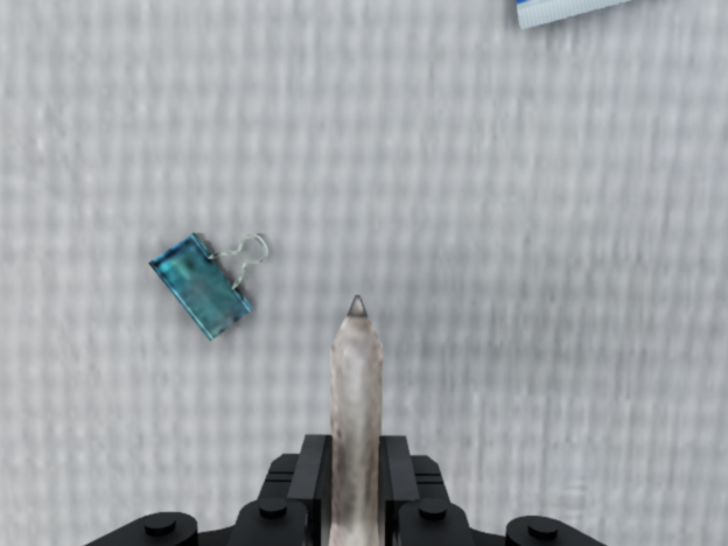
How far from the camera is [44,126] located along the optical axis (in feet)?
0.71

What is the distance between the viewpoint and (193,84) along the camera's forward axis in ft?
0.71

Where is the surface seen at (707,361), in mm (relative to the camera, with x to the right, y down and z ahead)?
(127, 33, 228)

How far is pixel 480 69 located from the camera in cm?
21.5

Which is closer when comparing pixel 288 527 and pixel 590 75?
pixel 288 527

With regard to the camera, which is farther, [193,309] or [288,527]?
[193,309]

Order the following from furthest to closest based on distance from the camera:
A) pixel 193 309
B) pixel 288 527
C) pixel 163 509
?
pixel 163 509 → pixel 193 309 → pixel 288 527

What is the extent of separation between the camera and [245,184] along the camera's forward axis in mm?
220

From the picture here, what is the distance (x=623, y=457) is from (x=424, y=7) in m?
0.18

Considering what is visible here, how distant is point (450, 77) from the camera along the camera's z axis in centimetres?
21.6

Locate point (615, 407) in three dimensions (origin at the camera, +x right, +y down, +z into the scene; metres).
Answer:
(0.094, 0.050, 0.230)

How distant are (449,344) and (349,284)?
43 mm

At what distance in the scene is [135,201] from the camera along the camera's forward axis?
0.22 meters

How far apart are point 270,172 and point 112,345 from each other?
0.09m

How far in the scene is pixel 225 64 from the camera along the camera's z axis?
0.706ft

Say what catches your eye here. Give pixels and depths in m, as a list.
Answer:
- beige pen [350, 533]: 0.145 m

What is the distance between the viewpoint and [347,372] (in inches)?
5.55

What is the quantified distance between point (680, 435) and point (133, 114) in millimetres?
231
